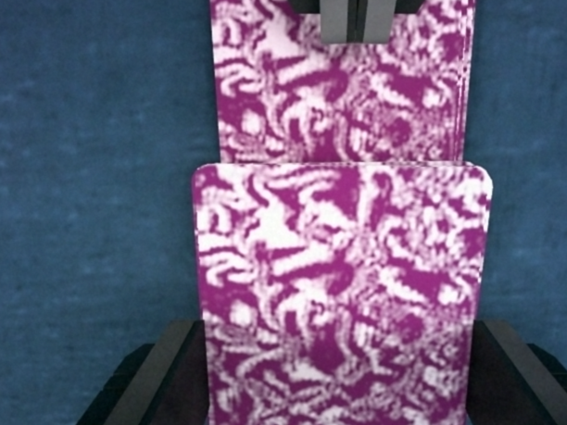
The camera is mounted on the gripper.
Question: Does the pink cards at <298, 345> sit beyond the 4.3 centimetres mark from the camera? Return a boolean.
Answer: true

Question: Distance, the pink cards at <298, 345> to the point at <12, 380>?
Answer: 9.7 centimetres

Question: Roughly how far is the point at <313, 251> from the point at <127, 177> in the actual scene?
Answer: 5.9 centimetres

